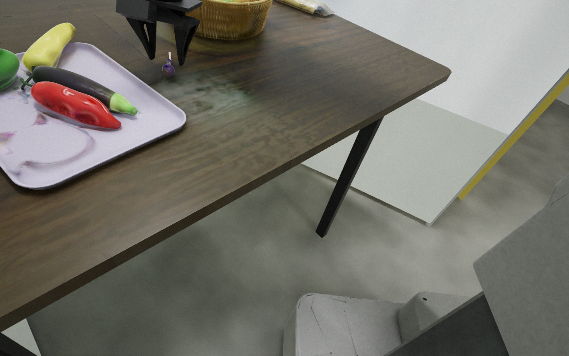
Which is farther from the spot the photo was taken from, the yellow long pepper at (37, 54) or the point at (509, 253)? The yellow long pepper at (37, 54)
Is the point at (402, 36) nearer the camera than the red chili pepper at (50, 96) is? (Y/N) N
What's the camera's distance to the point at (465, 177)? About 45.9 inches
From the red chili pepper at (50, 96), how far is the yellow long pepper at (37, 54)? About 4.5 inches
